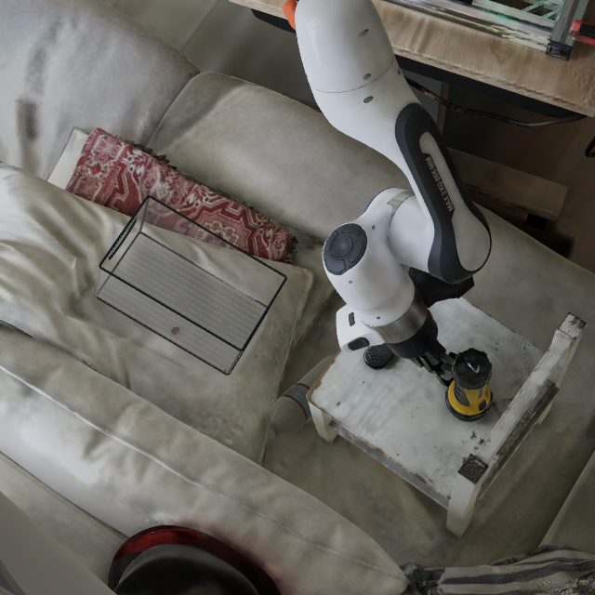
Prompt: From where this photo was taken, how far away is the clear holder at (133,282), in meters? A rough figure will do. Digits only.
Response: 2.2

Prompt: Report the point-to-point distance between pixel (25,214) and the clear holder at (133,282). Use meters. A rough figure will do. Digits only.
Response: 0.2

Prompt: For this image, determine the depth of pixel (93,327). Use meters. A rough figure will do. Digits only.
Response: 2.1

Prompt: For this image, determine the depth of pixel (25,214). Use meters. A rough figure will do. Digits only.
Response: 2.2

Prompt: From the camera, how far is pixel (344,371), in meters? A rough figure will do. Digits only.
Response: 2.0

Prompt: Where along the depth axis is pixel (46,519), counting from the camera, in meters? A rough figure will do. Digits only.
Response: 1.9

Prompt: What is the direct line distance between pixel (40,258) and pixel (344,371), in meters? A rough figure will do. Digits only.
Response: 0.5

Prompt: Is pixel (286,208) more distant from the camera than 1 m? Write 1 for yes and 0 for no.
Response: 1

